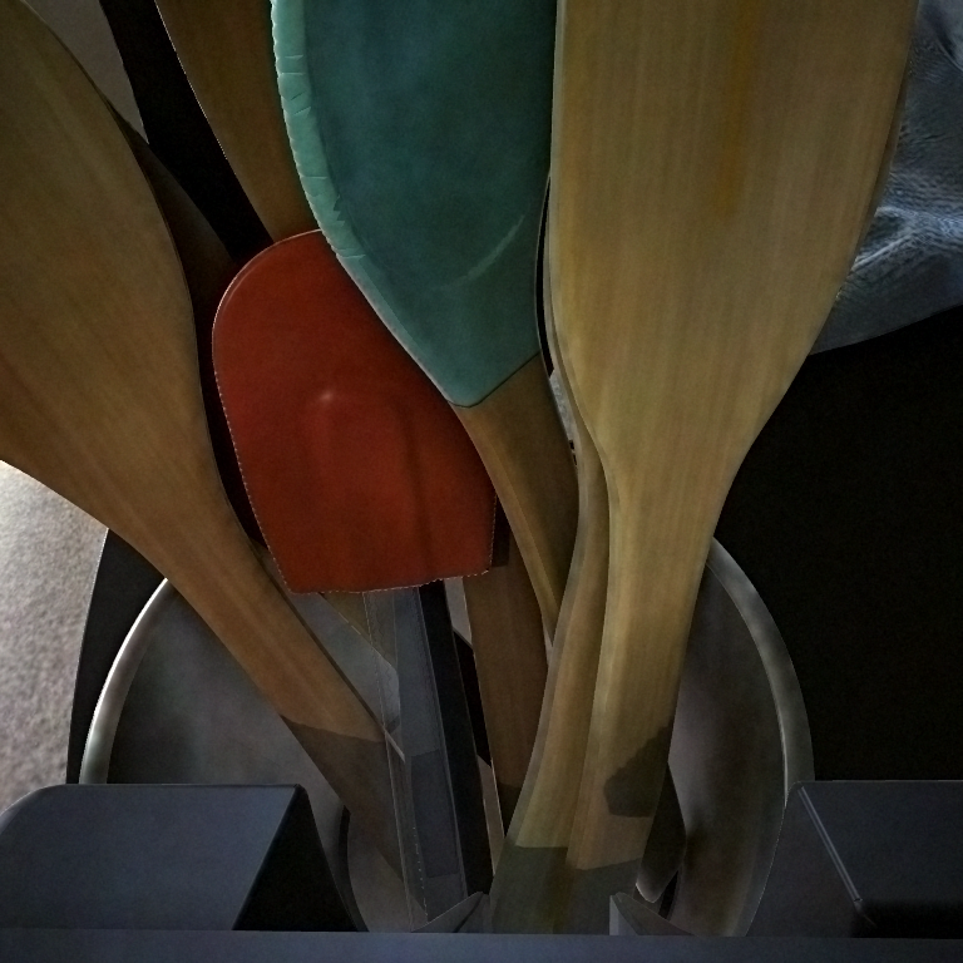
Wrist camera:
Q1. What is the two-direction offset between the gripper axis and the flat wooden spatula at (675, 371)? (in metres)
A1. Shift it 0.019 metres right and 0.095 metres up.

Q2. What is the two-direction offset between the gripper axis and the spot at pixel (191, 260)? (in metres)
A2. Shift it 0.074 metres left and 0.110 metres up.

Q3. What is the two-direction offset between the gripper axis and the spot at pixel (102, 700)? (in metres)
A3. Shift it 0.095 metres left and 0.022 metres up.

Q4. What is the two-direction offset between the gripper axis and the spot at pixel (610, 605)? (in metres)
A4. Shift it 0.012 metres right and 0.043 metres up.

